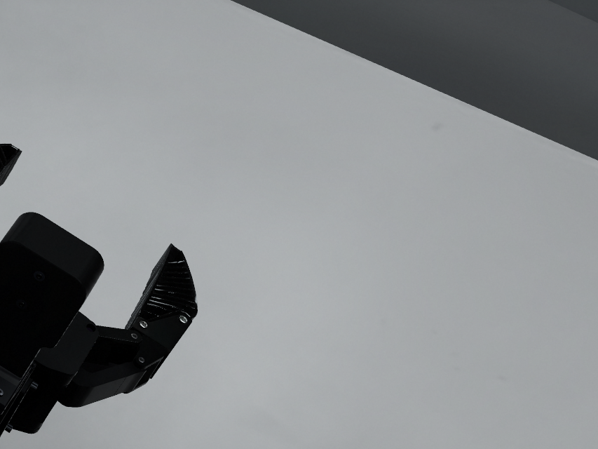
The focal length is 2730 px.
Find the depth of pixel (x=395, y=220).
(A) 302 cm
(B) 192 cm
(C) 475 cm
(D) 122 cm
(B) 192 cm
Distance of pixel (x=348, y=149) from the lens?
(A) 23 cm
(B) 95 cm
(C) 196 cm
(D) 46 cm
(C) 196 cm
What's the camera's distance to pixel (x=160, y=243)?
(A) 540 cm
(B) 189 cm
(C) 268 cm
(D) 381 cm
(B) 189 cm
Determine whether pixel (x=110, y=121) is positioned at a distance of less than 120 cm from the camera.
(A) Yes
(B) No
(B) No
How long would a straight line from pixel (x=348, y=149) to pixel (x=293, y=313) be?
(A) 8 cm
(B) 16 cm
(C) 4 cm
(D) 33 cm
(B) 16 cm
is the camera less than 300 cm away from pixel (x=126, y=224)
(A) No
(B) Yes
(B) Yes
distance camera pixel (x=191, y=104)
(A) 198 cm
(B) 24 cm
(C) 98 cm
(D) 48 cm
(A) 198 cm
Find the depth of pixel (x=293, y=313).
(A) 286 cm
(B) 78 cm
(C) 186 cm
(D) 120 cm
(C) 186 cm
